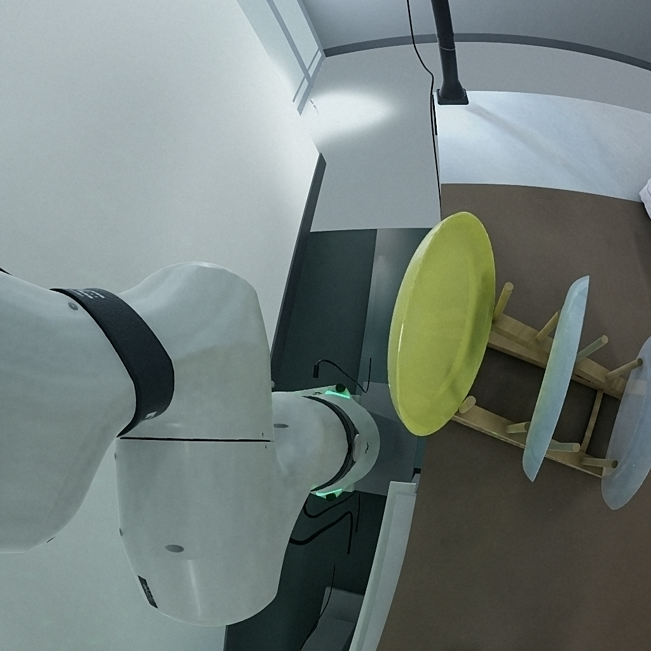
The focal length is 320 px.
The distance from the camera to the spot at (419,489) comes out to 35 centimeters.
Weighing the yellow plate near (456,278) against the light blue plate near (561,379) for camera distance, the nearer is the light blue plate.
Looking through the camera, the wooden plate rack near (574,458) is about 26 centimeters away.
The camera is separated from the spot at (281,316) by 129 centimeters.
